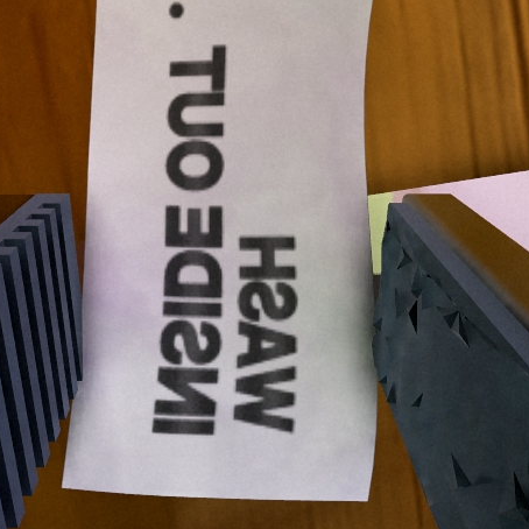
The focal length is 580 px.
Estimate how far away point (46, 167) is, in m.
0.135
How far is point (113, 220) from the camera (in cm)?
7.7
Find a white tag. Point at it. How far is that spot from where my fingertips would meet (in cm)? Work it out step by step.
Where the fingertips would meet: pixel (223, 284), depth ≈ 7.4 cm
White tag: pixel (244, 136), depth ≈ 7.7 cm
Ahead = object depth - fingertip depth = 7.7 - 7.4 = 0.3 cm
Right of the fingertips ≈ 0.3 cm
Down from the fingertips ≈ -2.0 cm
Straight-line distance = sqrt(ahead^2 + right^2 + down^2) = sqrt(0.3^2 + 0.3^2 + (-2.0)^2) = 2.0 cm
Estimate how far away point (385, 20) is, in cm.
12.9
